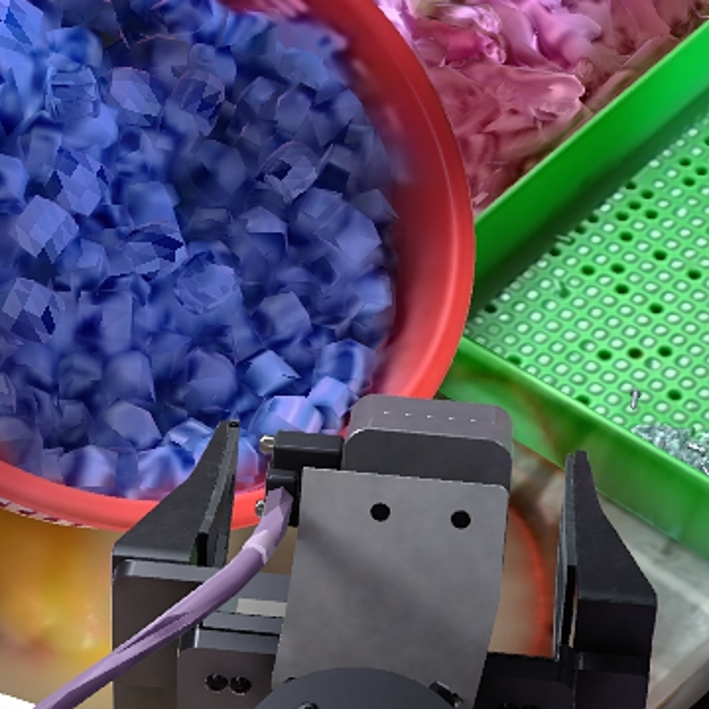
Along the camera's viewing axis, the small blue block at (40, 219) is 145 cm out.
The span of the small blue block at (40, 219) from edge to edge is 2 cm.
